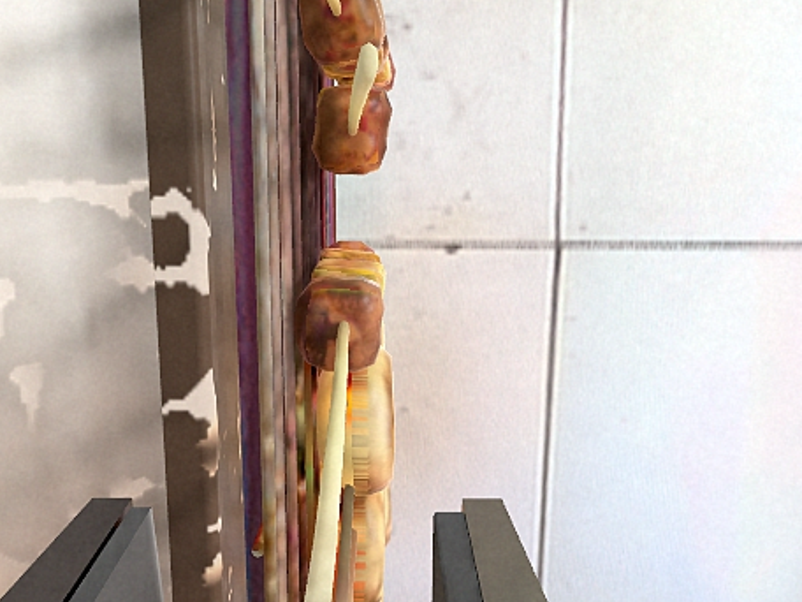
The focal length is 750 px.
[request] Pixel [180, 449] — how far ahead of the fingertips along the approach axis, in metres? Number only.
[reply] 0.067
[request] Left or right of the gripper: pixel [180, 449]?
[reply] left
[request] wrist camera vertical offset from the gripper axis to pixel [254, 90]
(Unit: metres)
[reply] up: 0.051
